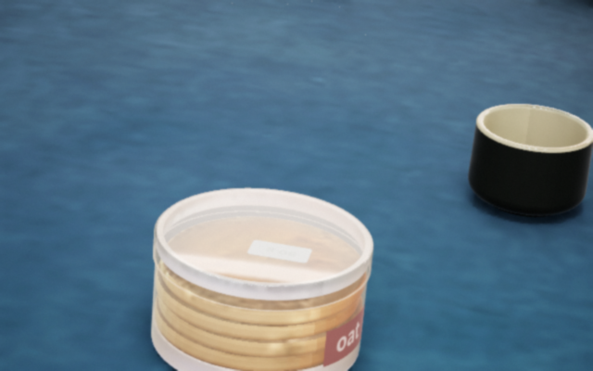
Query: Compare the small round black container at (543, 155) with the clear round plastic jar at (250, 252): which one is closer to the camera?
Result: The clear round plastic jar.
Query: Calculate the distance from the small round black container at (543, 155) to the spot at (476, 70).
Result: ~212 millimeters.
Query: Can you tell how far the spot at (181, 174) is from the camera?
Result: ~885 millimeters.
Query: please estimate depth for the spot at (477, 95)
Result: ~1018 millimeters.
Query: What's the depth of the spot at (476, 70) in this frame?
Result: ~1054 millimeters.
